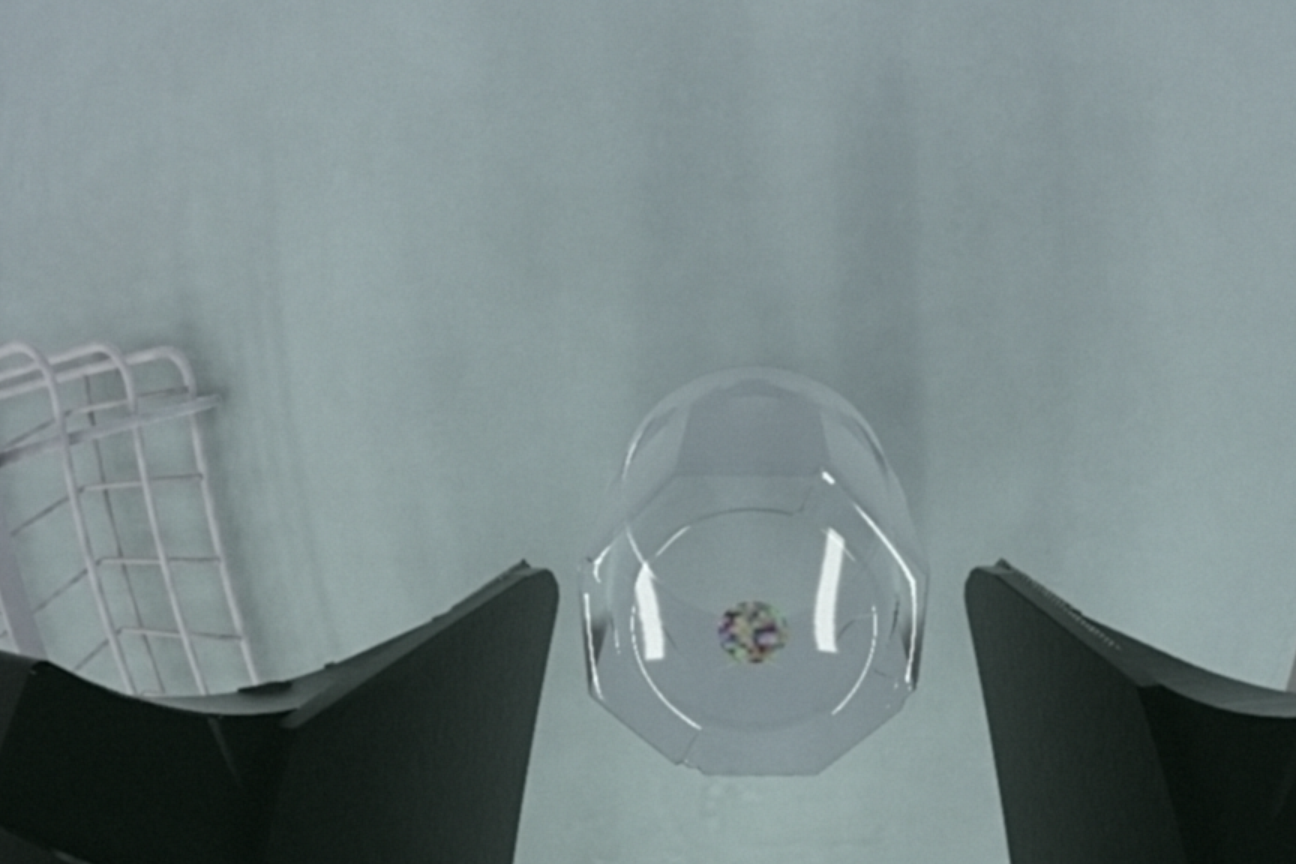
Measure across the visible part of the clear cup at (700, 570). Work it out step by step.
Physical span: about 6.2 cm
Edge pixels: (577, 570), (930, 570)
Span in pixels = 930 - 577 = 353 px
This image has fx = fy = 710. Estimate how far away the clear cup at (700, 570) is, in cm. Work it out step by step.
Depth = focal length * physical span / span in pixels = 710 * 6.2 / 353 = 12.5 cm
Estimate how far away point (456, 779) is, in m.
0.10
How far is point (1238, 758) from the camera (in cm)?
5.7
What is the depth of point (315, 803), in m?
0.06
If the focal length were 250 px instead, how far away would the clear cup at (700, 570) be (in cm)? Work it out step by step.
Depth = focal length * physical span / span in pixels = 250 * 6.2 / 353 = 4.4 cm
